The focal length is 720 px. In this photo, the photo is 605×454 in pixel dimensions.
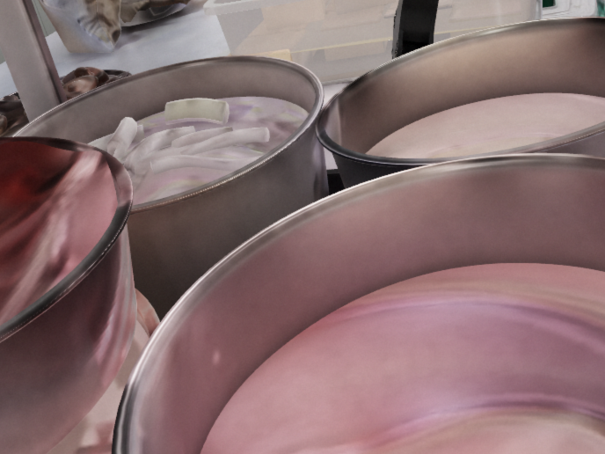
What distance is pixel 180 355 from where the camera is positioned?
253 mm

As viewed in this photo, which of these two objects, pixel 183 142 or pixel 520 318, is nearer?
pixel 520 318

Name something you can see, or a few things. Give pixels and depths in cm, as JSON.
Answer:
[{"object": "white strips", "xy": [120, 145], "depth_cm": 44.4}, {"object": "plastic bag", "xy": [82, 14], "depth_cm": 116.8}]

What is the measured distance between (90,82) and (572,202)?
539mm

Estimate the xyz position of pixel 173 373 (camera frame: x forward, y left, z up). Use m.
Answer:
(0.248, 0.044, -0.050)

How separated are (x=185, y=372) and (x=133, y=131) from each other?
24.2 cm

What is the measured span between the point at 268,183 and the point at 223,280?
9.8 cm

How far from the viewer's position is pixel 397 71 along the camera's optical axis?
0.443 m

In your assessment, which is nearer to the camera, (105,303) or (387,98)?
(105,303)

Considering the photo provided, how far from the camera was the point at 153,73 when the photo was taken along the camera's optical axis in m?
0.502

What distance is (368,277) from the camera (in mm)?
314

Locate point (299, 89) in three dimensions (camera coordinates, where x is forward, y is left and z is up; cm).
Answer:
(45.6, 0.2, 8.7)

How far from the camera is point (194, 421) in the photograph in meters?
0.257

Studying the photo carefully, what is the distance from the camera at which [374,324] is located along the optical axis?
302mm

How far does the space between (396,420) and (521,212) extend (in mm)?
102

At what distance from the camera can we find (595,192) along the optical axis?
277mm

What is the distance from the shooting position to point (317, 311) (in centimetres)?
30.8

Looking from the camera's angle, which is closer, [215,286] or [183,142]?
[215,286]
